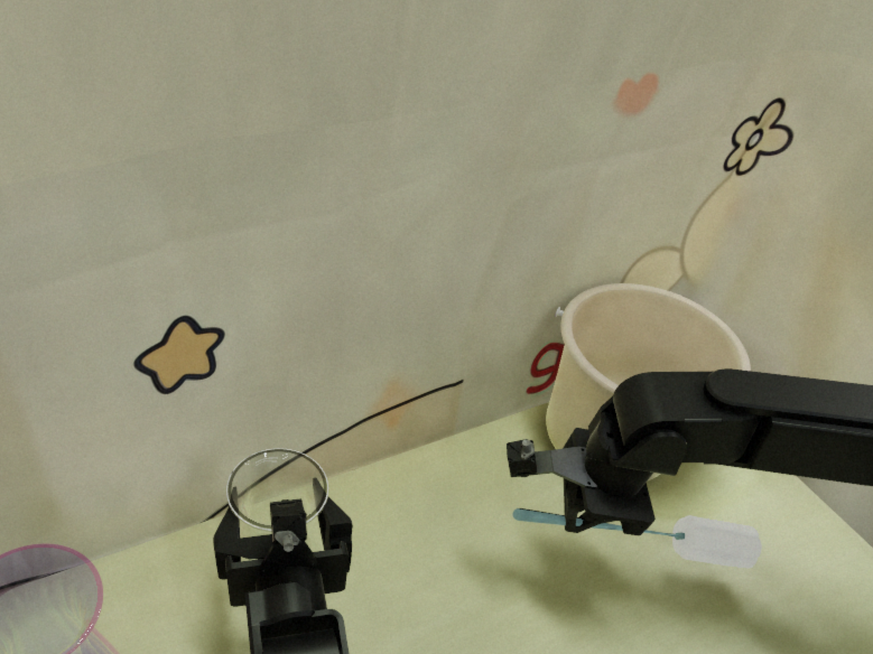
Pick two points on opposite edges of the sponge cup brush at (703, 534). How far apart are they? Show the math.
Physical size: about 4.4 cm
Opposite edges: (699, 560), (706, 518)
Size in pixels = sqrt((706 - 699)^2 + (560 - 518)^2) = 43 px
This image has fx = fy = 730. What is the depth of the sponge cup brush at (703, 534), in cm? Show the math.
Depth = focal length * physical size / size in pixels = 730 * 4.4 / 43 = 74.7 cm
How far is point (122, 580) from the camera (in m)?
0.777
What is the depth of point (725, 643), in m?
0.792
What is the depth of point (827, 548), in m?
0.889
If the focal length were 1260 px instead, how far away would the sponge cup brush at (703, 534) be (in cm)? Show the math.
Depth = focal length * physical size / size in pixels = 1260 * 4.4 / 43 = 128.9 cm
